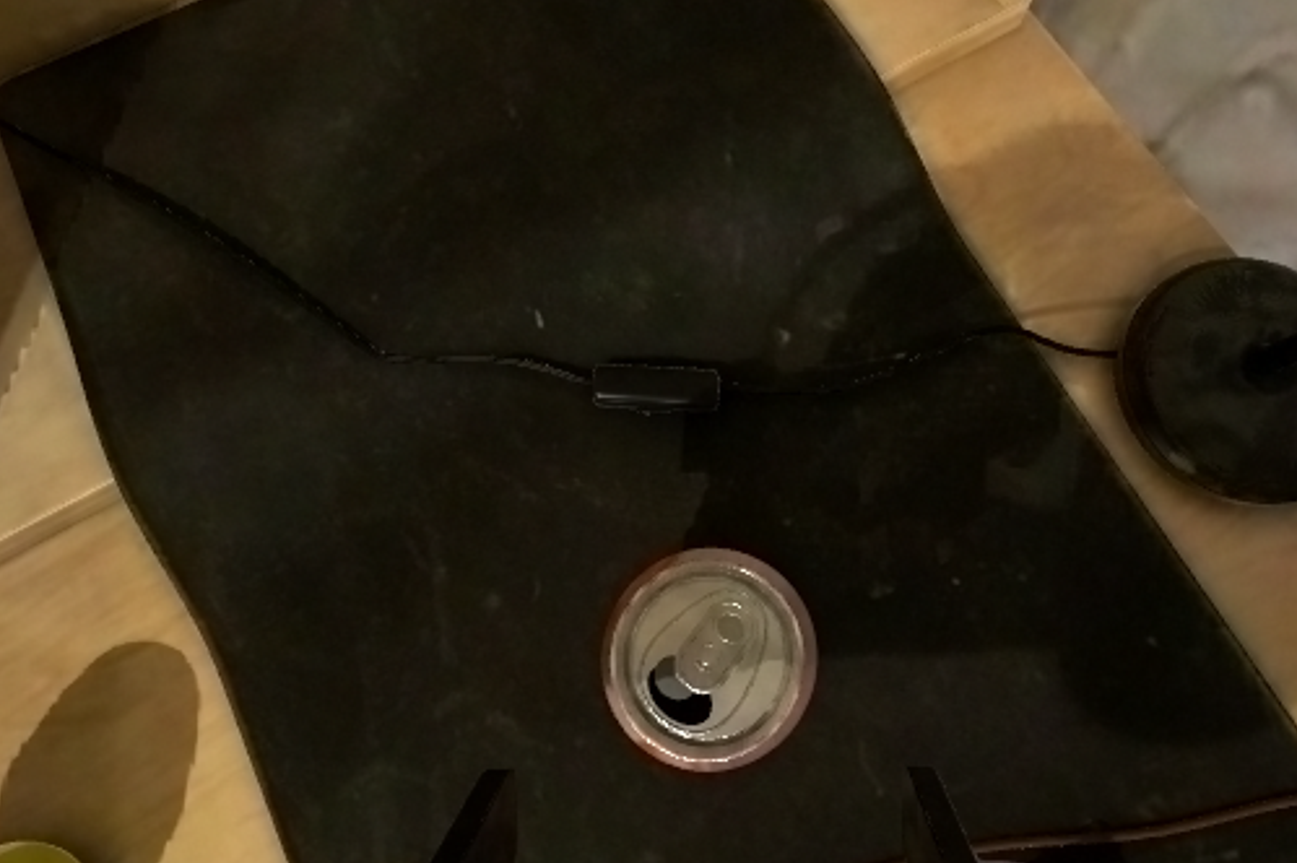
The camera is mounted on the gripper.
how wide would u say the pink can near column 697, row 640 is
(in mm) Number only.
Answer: 65
